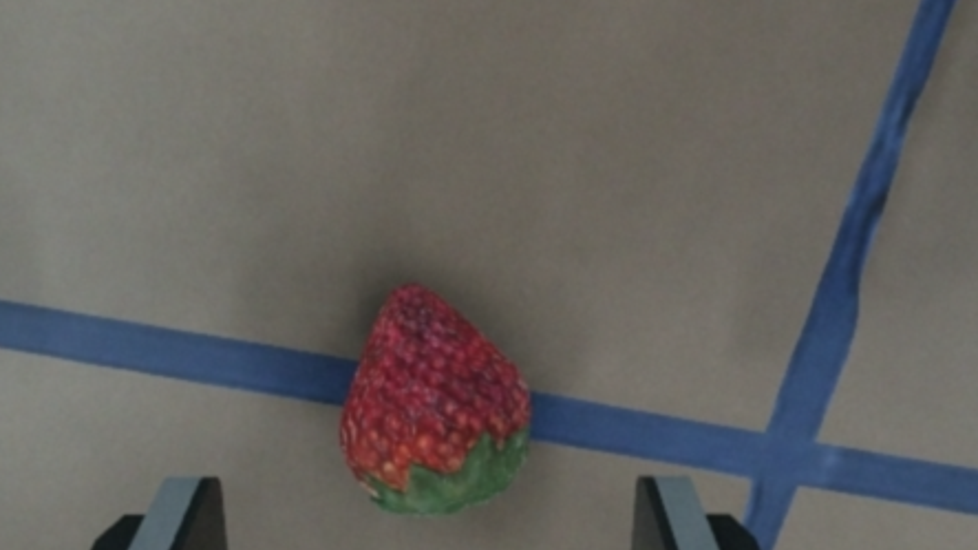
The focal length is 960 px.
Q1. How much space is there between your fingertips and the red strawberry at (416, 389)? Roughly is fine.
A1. 1 inch.

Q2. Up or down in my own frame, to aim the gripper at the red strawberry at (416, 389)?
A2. Go up.

